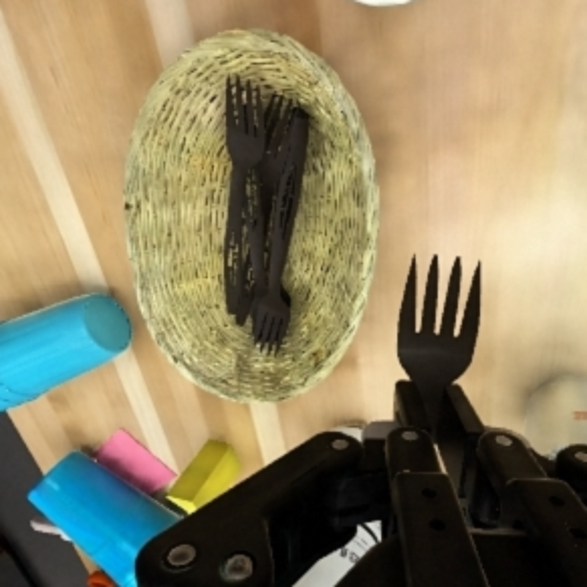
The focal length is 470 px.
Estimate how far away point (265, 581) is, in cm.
7.7
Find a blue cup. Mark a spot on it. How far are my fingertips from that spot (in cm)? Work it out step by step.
Where the fingertips would meet: at (425, 408), depth ≈ 16.8 cm
Blue cup: at (85, 335), depth ≈ 36.5 cm
Forward = object depth - fingertip depth = 36.5 - 16.8 = 19.7 cm
Right of the fingertips ≈ -22.6 cm
Down from the fingertips ≈ -3.5 cm
Straight-line distance = √(forward² + right² + down²) = √(19.7² + (-22.6)² + (-3.5)²) = 30.2 cm
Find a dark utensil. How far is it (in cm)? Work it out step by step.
Position in the image: (259, 251)
Opposite edges: (250, 167), (258, 304)
Apparent size = √((258 - 250)² + (304 - 167)²) = 137 px
True size ≈ 9.9 cm
Depth = focal length × true size / apparent size = 470 × 9.9 / 137 = 34.0 cm
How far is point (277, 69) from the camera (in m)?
0.260
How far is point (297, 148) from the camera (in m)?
0.277
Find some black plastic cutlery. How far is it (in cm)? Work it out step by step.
Position in the image: (271, 303)
Opposite edges: (267, 356), (302, 117)
Apparent size = √((302 - 267)² + (356 - 117)²) = 242 px
True size ≈ 16.6 cm
Depth = focal length × true size / apparent size = 470 × 16.6 / 242 = 32.2 cm
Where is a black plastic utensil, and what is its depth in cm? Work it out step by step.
Position in the image: (446, 356)
Opposite edges: (397, 338), (473, 353)
Apparent size = √((473 - 397)² + (353 - 338)²) = 77 px
True size ≈ 2.5 cm
Depth = focal length × true size / apparent size = 470 × 2.5 / 77 = 15.3 cm
